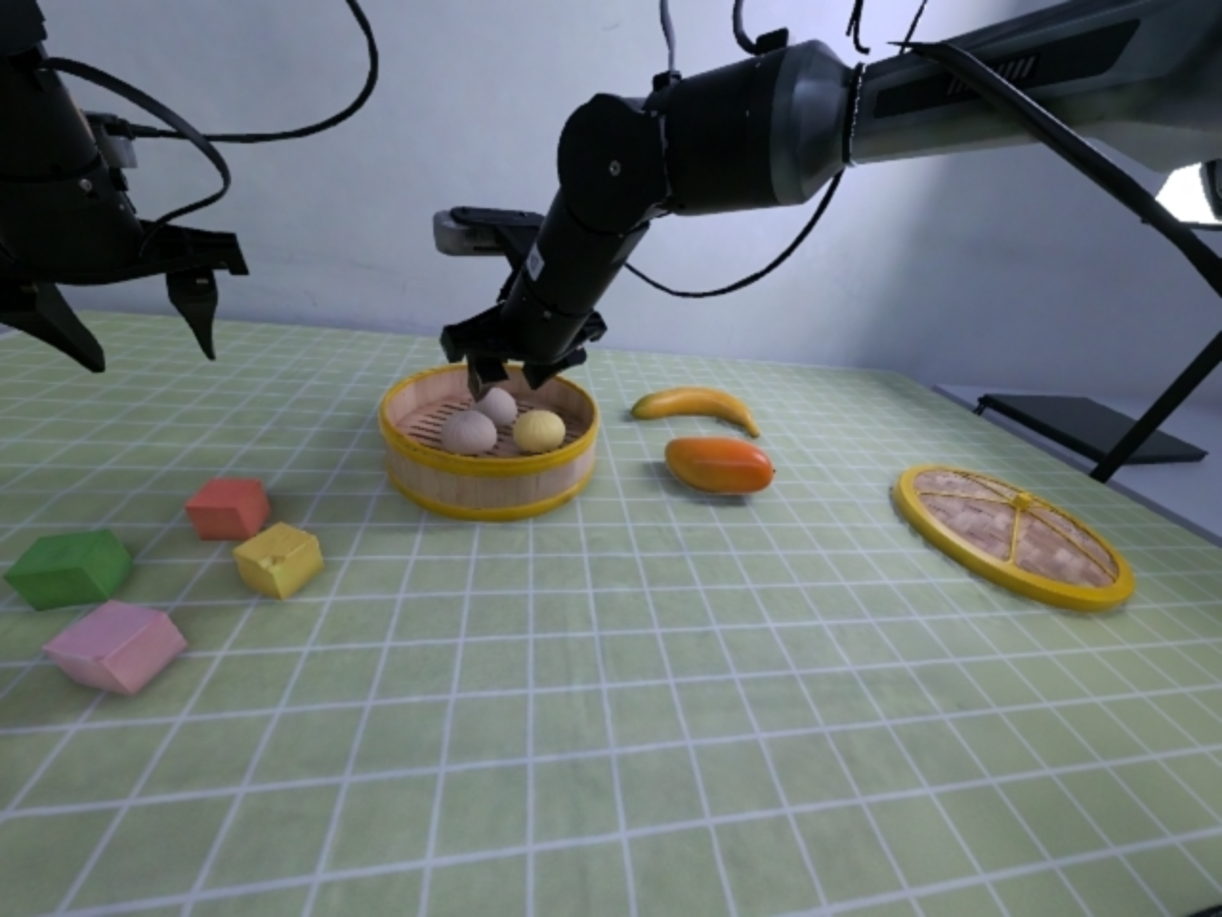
Which is farther away in this picture, the white bun at x=476, y=432 or the black rectangular slab at x=1093, y=436? Use a full sentence.
Given the white bun at x=476, y=432 and the black rectangular slab at x=1093, y=436, the farther one from the lens is the black rectangular slab.
In the real world, how long is the orange mango at x=730, y=459 (centimetres)? Use a full sentence.
The object referred to as the orange mango at x=730, y=459 is roughly 11.0 cm long.
Planning a pinch grasp on the orange mango at x=730, y=459: how wide is it (centimetres)? Use a full sentence.
Measured across, the orange mango at x=730, y=459 comes to 6.5 cm.
I'd like to know the distance between the yellow rimmed steamer lid at x=1014, y=541 and the green block at x=46, y=585. (Unit: centimetres) Use a full sentence.
The distance separating the yellow rimmed steamer lid at x=1014, y=541 and the green block at x=46, y=585 is roughly 77.8 cm.
